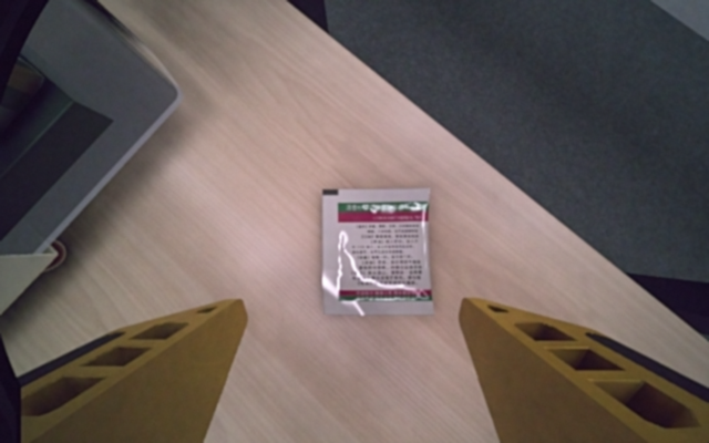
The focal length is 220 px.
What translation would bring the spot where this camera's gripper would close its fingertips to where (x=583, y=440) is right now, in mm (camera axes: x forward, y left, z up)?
(-51, -48, -7)

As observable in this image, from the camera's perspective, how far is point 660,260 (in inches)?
30.79

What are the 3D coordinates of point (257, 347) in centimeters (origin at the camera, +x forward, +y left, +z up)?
(14.3, 6.3, -8.1)

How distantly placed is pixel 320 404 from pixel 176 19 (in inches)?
11.34

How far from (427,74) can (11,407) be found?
106.7 cm

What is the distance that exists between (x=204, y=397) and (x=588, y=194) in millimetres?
1175

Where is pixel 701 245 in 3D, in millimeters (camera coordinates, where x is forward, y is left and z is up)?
(784, -1231, -84)

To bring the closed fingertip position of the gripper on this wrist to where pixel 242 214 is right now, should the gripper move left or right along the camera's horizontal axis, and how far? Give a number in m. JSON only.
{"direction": "left", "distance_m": 0.074}

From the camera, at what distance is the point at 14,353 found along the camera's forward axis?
0.15m

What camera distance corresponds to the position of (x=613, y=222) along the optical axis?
797 mm

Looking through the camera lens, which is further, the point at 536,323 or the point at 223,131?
the point at 223,131

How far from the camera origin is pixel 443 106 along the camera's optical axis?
0.84m

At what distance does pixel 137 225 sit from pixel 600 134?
4.274 feet

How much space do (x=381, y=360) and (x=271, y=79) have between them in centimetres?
20.6

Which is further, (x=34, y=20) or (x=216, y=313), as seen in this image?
(x=216, y=313)

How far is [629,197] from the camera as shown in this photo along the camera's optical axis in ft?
2.63

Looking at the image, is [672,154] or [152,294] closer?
[152,294]

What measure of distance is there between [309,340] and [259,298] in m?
0.04

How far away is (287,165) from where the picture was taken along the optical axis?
153 mm

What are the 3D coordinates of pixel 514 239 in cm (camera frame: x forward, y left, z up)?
(14.5, -10.5, -1.2)

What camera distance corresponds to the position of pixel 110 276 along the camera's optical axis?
0.15m

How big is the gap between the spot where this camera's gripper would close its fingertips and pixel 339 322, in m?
0.06

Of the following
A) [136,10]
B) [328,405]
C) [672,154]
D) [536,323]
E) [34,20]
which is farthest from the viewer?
[672,154]

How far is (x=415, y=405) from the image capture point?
0.453 feet

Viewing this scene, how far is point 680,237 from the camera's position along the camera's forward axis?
0.79m

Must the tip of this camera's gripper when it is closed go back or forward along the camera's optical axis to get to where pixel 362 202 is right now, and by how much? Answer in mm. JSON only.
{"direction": "forward", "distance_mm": 50}

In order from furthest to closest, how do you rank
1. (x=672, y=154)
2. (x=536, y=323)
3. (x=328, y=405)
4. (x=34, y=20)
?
1. (x=672, y=154)
2. (x=328, y=405)
3. (x=536, y=323)
4. (x=34, y=20)
